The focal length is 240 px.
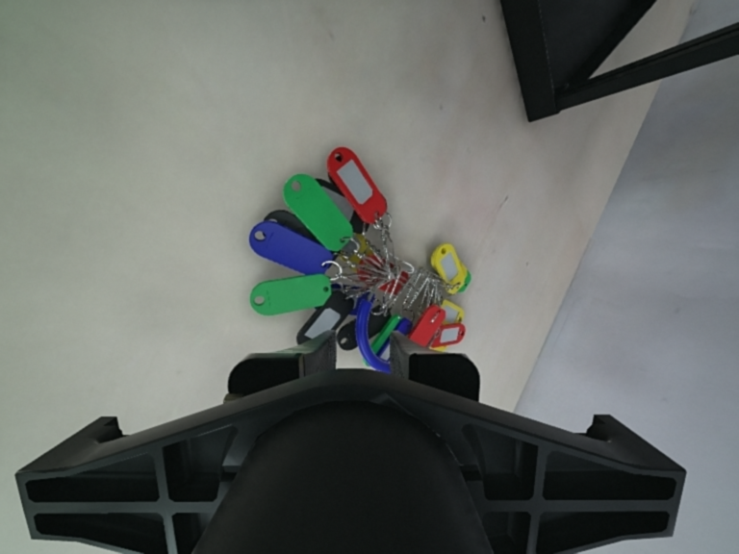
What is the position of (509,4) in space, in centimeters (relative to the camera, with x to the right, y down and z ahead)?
(10.5, -20.4, 17.6)

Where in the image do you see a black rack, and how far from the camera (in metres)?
(546,77), 0.193 metres

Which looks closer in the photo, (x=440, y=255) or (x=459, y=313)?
(x=440, y=255)

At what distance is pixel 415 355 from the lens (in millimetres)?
79

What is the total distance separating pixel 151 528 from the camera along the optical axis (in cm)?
6.4

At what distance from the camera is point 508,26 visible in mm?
185

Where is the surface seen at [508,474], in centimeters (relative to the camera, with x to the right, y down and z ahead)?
(3.7, 5.2, 6.2)

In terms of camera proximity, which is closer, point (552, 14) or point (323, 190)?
point (323, 190)

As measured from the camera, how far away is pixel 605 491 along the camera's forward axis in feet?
0.197

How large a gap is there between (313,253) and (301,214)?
0.078 ft

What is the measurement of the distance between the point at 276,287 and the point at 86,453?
90mm

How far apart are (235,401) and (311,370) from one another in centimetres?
3.2

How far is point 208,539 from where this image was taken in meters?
0.036

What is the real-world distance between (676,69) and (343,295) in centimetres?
25.7

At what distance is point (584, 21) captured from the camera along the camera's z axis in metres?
0.229

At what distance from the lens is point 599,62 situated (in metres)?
0.222

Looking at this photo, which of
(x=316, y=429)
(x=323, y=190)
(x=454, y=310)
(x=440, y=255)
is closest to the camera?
(x=316, y=429)

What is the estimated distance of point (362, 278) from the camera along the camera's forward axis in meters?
0.164
